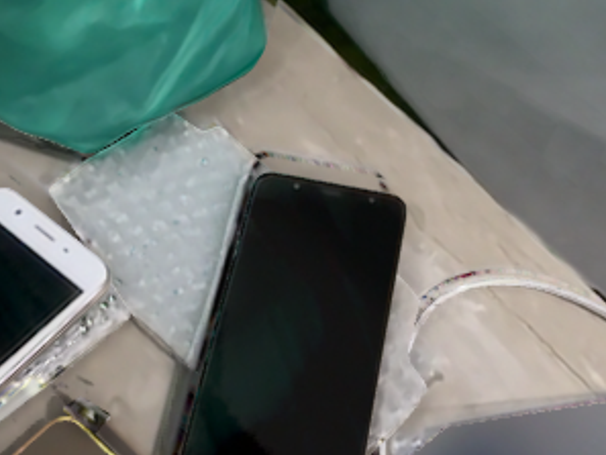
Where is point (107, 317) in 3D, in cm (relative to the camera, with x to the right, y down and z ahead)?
(-8.7, 4.0, 43.6)

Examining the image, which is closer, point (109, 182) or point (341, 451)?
point (341, 451)

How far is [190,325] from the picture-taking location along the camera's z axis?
43.3 centimetres

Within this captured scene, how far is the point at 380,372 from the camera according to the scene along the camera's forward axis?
0.427 meters

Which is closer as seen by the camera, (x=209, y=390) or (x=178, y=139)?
(x=209, y=390)

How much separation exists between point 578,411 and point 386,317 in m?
0.095

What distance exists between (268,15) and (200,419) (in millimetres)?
217

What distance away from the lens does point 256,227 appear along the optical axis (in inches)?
17.58

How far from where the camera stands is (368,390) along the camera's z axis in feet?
1.342

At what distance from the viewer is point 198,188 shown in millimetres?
467

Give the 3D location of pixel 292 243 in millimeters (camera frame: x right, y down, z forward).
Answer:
(-4, 8, 443)

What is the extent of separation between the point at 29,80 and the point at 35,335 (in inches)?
4.53

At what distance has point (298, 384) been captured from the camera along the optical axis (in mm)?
409

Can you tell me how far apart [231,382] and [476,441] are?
0.109m

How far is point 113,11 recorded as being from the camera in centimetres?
43.1

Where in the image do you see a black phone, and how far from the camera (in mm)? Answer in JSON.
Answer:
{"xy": [309, 268], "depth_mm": 437}

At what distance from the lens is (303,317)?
425mm
